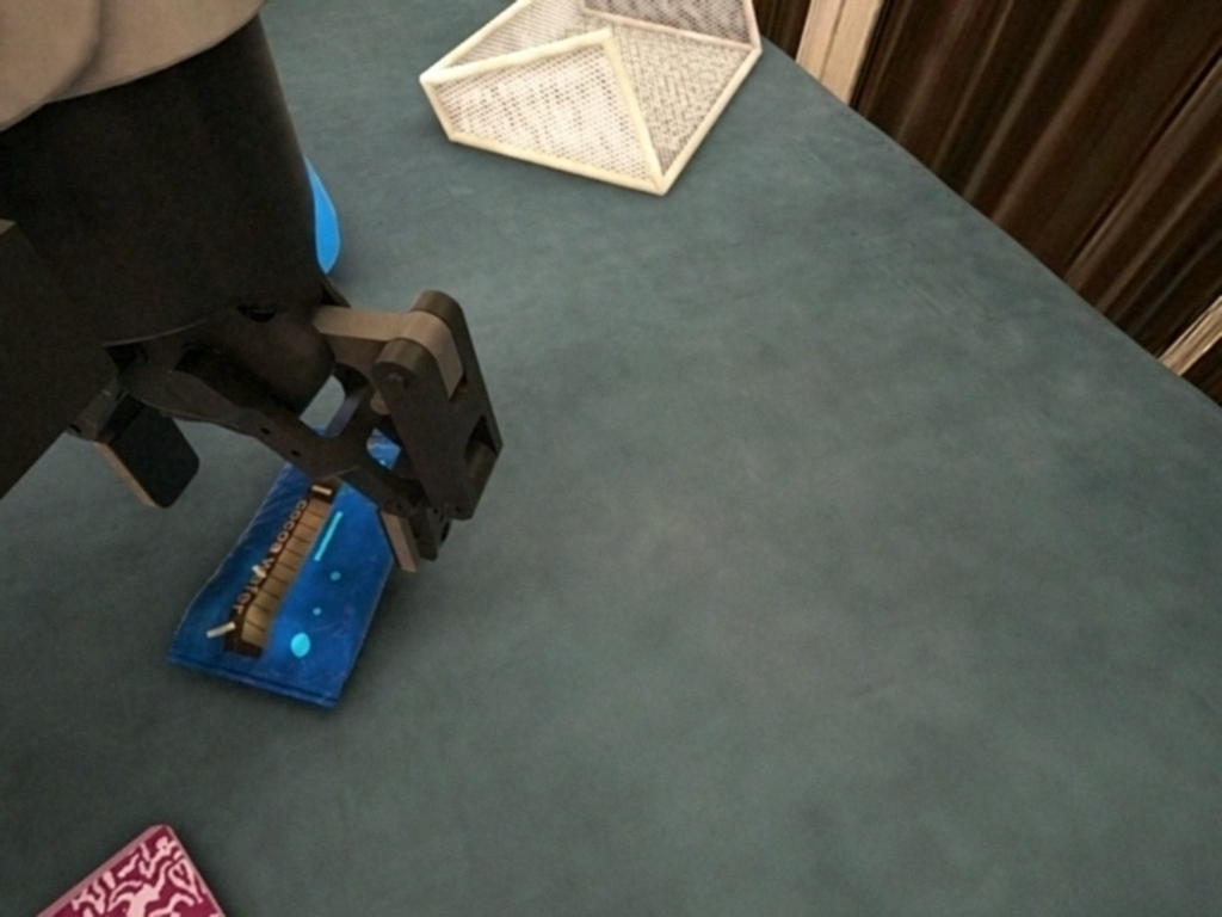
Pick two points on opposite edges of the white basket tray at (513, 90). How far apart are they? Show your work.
True span ~ 19.8 cm
Opposite edges: (428, 97), (730, 97)
Span in the image = 730 - 428 = 302 px
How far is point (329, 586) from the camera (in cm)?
25.3
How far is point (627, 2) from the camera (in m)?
0.55
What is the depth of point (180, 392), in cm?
16.9
